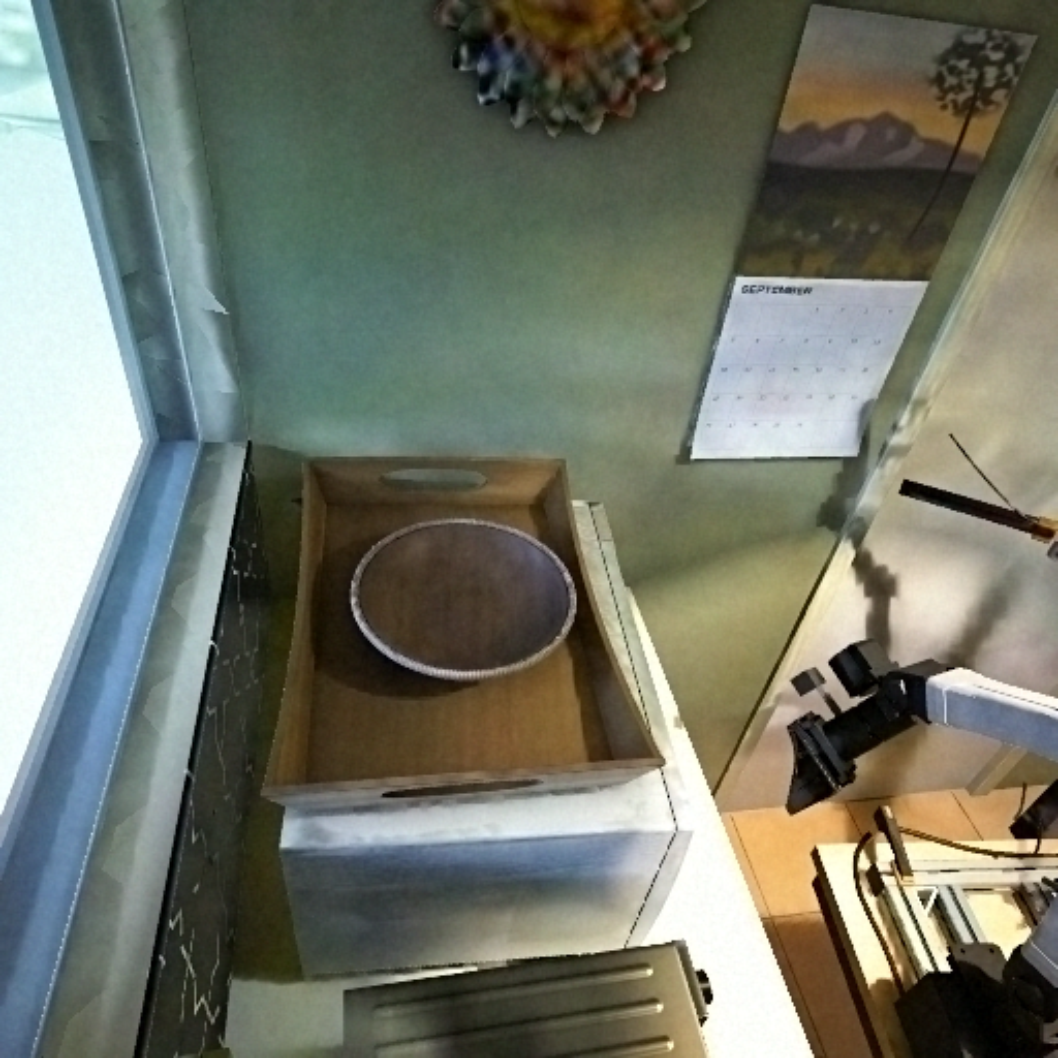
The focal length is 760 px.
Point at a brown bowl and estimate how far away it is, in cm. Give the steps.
Pixel: (449, 629)
Endpoints: (351, 590), (576, 608)
Size in the image = √((576 - 351)² + (608 - 590)²) = 226 px
Real size ≈ 25.1 cm
Depth = focal length × real size / size in the image = 760 × 25.1 / 226 = 84.4 cm
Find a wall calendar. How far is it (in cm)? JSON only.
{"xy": [796, 327], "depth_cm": 111.5}
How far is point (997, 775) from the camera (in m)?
2.208
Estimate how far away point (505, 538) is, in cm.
94.4
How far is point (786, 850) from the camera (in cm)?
206.9
